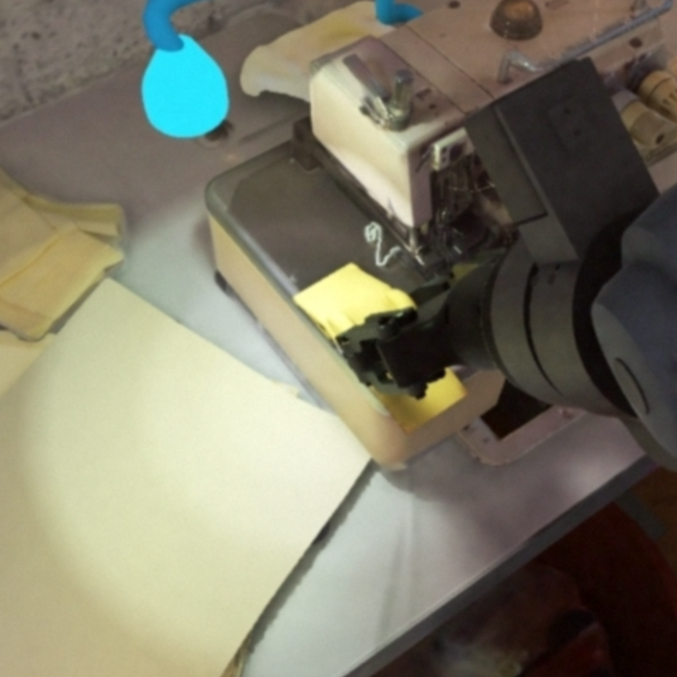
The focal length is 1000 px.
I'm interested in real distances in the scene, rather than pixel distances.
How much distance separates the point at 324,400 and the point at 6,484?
0.214 metres

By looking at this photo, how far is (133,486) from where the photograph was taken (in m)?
0.635

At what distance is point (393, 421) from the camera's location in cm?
58.5

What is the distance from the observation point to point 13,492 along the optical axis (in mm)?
633

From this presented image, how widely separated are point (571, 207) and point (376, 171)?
251mm

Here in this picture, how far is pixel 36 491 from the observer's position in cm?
63.3

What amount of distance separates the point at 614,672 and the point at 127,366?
0.611m

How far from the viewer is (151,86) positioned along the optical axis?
439 millimetres

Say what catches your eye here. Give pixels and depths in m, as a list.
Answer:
- tension knob (655, 81): 0.591 m

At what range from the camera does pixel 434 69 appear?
1.883ft

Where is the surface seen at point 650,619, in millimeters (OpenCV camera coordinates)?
(299, 270, 958)

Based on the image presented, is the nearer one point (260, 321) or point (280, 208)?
point (280, 208)

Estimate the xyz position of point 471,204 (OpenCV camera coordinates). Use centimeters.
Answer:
(8.1, -8.2, 60.7)

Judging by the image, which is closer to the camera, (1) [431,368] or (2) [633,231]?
(2) [633,231]

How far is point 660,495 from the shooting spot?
4.594 feet

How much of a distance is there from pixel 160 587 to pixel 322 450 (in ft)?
0.437

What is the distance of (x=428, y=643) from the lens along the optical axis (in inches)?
37.86

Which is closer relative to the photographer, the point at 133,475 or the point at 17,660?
the point at 17,660
